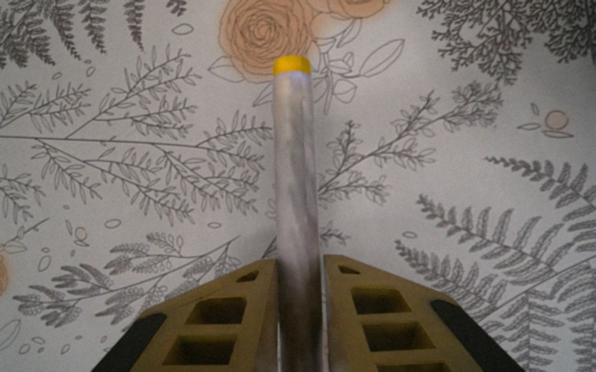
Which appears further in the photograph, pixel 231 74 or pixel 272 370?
pixel 231 74

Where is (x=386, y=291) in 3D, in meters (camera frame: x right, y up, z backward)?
(0.020, -0.024, -0.074)

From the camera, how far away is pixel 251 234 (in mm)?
140

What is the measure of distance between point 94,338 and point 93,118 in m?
0.100

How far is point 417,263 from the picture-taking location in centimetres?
13.1

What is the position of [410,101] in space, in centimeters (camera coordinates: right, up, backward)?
(4.4, 3.3, -13.0)

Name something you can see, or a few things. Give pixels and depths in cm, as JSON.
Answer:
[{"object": "gray cylinder", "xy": [292, 79], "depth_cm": 9.6}]

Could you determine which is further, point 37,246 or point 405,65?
point 37,246

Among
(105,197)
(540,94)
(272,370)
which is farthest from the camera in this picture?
(105,197)

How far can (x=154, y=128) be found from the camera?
0.475ft

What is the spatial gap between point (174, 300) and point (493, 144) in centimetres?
12.1

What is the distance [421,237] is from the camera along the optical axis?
0.427 feet

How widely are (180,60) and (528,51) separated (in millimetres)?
137

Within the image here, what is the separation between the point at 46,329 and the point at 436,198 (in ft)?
0.603

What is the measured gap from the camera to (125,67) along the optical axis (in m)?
0.146

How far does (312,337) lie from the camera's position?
0.091 meters

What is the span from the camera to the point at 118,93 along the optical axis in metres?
0.147

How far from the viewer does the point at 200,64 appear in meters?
0.141
